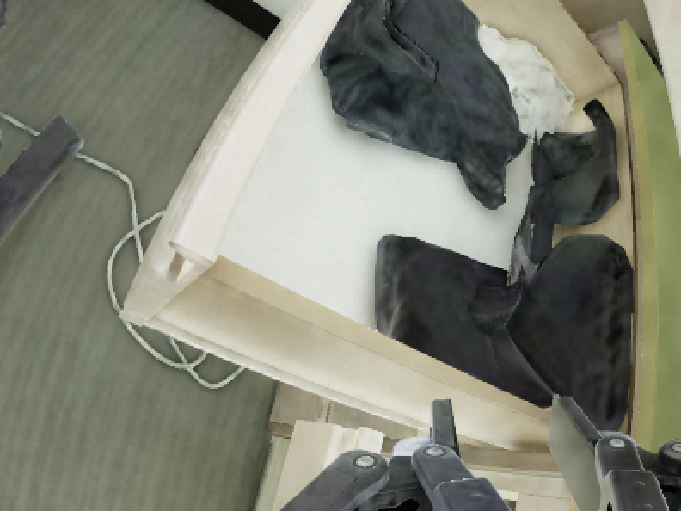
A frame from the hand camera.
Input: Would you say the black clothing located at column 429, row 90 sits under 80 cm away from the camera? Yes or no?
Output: Yes
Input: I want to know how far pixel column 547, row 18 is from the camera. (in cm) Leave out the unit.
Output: 58.5
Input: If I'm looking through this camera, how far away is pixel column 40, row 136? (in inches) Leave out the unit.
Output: 26.5
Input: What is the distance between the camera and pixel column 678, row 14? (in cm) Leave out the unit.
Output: 33.0
